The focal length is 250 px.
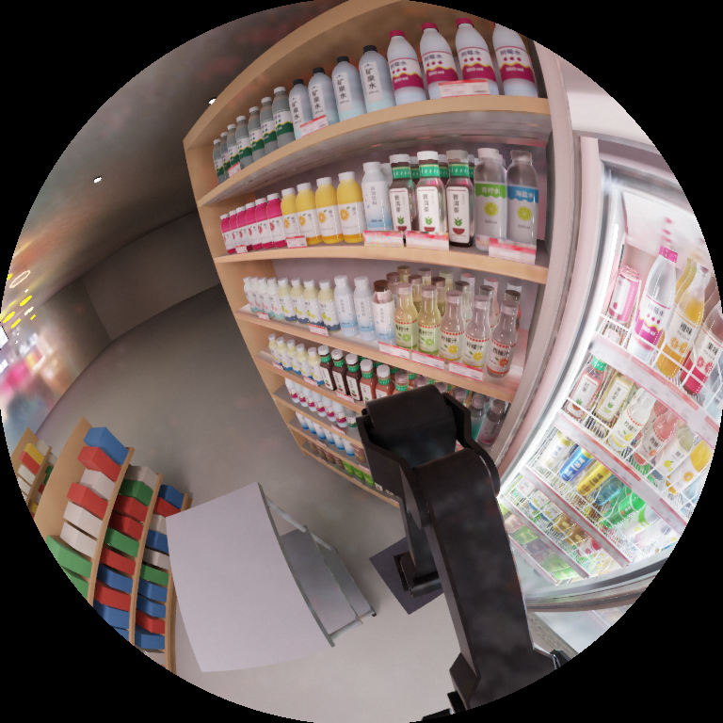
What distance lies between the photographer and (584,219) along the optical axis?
212mm

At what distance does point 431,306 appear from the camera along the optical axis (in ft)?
1.916

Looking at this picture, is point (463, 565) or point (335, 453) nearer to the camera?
point (463, 565)

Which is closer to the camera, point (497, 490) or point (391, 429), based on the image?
point (497, 490)

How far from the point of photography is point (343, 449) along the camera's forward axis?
152.2cm

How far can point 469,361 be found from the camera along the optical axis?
1.912 ft

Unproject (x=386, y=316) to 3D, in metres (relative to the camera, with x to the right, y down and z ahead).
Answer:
(0.067, -0.119, 0.661)

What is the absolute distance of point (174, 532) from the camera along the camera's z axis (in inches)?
20.41

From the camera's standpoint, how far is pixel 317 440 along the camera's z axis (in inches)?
64.05

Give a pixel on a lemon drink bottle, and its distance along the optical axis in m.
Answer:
(479, 338), 0.531 m

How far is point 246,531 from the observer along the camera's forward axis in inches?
21.55

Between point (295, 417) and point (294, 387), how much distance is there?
1.767ft

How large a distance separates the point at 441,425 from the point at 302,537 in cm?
112.1

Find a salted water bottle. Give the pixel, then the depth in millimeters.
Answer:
(526, 207), 315 millimeters

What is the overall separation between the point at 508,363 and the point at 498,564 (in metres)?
0.537

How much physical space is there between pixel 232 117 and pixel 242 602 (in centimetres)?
156.0

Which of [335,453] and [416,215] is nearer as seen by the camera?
[416,215]

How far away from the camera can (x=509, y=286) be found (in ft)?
1.809

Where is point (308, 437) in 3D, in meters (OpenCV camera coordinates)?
(-0.367, 0.523, 1.654)
